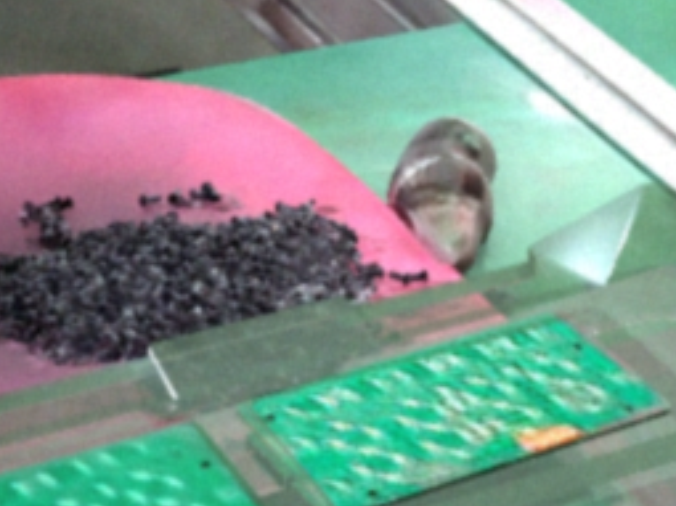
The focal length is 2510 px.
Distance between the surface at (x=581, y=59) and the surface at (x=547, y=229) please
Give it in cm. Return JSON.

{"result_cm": 11.8}

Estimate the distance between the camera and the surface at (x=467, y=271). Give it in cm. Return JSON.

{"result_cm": 76.4}

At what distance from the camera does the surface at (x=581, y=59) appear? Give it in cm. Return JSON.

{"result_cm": 89.8}

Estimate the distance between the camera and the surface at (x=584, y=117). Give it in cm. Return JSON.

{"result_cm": 86.1}

